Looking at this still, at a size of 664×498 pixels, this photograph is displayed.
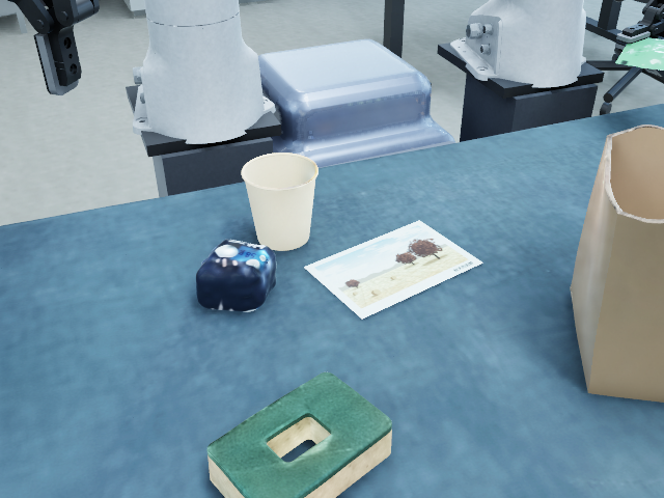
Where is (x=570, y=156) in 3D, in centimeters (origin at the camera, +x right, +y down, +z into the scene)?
(28.8, -11.2, 85.5)

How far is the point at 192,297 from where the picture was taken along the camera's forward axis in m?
0.635

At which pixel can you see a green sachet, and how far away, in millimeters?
(643, 53), 835 millimeters

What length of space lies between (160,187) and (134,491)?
1.910ft

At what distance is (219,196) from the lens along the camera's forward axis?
2.563ft

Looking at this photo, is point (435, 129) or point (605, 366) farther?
point (435, 129)

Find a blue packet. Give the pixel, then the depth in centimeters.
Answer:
[236, 265], 60.1 centimeters

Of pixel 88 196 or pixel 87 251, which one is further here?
pixel 88 196

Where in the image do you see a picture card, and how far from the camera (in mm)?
(414, 250), 689 mm

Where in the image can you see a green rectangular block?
(239, 465)

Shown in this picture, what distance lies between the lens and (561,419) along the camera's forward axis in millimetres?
514

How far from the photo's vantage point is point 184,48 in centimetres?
81.9

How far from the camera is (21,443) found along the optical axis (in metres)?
0.500

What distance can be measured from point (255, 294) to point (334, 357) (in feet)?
0.298

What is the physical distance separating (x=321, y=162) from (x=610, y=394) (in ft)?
1.761

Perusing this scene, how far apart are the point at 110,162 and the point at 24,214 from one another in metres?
0.384

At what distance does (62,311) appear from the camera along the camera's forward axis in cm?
61.9

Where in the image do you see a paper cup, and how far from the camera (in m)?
(280,209), 0.659 m

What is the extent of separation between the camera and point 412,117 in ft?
3.333

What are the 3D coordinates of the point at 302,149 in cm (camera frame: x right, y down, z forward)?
(-4.0, -13.6, 96.8)

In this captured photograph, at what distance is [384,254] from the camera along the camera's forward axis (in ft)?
2.243

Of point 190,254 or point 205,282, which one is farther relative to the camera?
point 190,254
